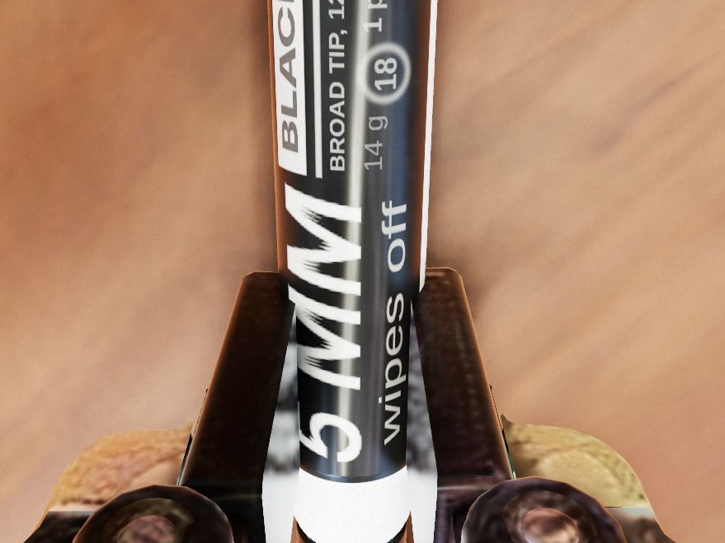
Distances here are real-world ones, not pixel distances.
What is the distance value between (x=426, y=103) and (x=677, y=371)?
0.056m

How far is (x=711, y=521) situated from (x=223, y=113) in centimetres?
9.4

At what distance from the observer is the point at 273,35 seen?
0.080 meters

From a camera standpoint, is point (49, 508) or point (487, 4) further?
point (487, 4)

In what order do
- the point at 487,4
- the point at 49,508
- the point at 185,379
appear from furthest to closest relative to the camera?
the point at 185,379 → the point at 487,4 → the point at 49,508

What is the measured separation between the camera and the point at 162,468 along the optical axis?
0.071 m

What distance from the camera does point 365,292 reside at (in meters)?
0.086

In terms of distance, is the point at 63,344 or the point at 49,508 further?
the point at 63,344

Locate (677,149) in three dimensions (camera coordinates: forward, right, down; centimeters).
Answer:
(9.8, 3.8, -1.5)

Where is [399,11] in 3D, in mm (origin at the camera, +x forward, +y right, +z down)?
(75, 3, -24)

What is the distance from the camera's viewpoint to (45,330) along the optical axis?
0.108 metres

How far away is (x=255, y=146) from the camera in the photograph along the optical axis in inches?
3.82

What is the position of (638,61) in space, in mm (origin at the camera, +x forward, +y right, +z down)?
(93, 32, -24)

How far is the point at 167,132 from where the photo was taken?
0.096 metres

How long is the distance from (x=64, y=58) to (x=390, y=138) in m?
0.041

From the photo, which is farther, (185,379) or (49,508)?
(185,379)

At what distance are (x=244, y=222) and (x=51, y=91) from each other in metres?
0.027

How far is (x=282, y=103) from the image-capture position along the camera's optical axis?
0.081 m

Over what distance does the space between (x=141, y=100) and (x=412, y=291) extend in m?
0.039

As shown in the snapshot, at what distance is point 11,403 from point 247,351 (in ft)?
0.164

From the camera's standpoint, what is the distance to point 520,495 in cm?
6.2

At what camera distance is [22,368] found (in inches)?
4.33

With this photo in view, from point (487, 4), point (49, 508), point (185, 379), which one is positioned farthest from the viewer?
point (185, 379)
